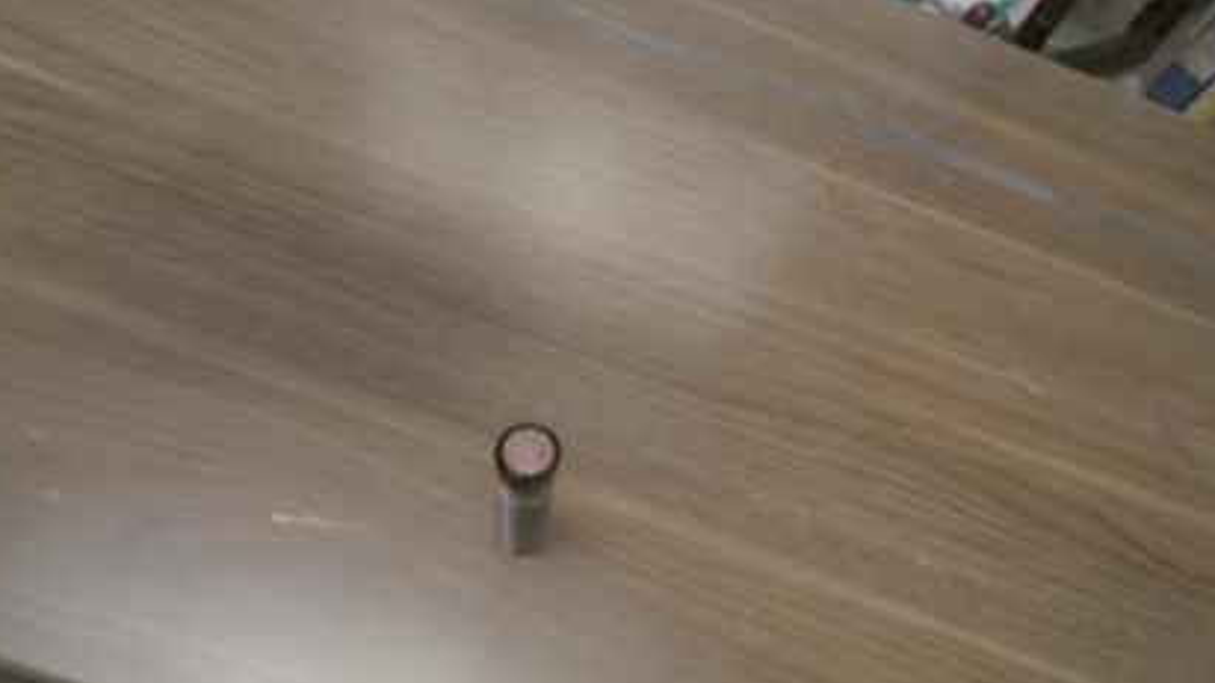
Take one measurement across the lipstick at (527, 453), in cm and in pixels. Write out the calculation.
Physical span: about 2.4 cm
Endpoints: (527, 422), (527, 504)
Span in pixels = 504 - 422 = 82 px
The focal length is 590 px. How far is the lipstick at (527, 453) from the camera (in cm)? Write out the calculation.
Distance from the camera = focal length * physical span / span in pixels = 590 * 2.4 / 82 = 17.3 cm
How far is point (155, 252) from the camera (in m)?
0.256
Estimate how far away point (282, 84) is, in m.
0.331
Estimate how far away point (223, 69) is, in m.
0.326
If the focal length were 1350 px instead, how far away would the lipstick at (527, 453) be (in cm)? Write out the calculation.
Distance from the camera = focal length * physical span / span in pixels = 1350 * 2.4 / 82 = 39.5 cm
